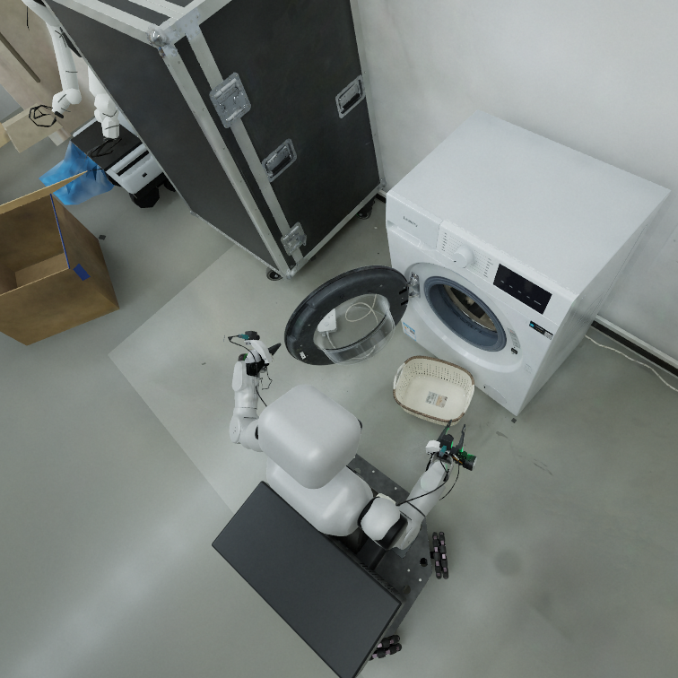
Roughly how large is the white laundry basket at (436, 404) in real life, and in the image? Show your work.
Physical size: about 30.2 cm
Opposite edges: (394, 375), (469, 402)
Apparent size = sqrt((469 - 394)^2 + (402 - 375)^2) = 80 px
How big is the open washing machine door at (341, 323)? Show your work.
Physical size: about 47.0 cm
Opposite edges: (292, 356), (407, 280)
Apparent size = sqrt((407 - 292)^2 + (356 - 280)^2) = 138 px
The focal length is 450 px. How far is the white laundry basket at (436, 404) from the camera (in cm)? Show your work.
Depth = focal length * physical size / apparent size = 450 * 30.2 / 80 = 169.9 cm
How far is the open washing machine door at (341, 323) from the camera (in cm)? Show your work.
Depth = focal length * physical size / apparent size = 450 * 47.0 / 138 = 153.3 cm
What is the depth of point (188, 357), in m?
2.218
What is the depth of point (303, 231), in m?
2.023
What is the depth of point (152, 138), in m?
1.905
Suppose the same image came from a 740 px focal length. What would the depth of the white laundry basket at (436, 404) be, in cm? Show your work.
Depth = focal length * physical size / apparent size = 740 * 30.2 / 80 = 279.4 cm
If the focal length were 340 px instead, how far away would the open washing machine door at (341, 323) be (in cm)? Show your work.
Depth = focal length * physical size / apparent size = 340 * 47.0 / 138 = 115.8 cm
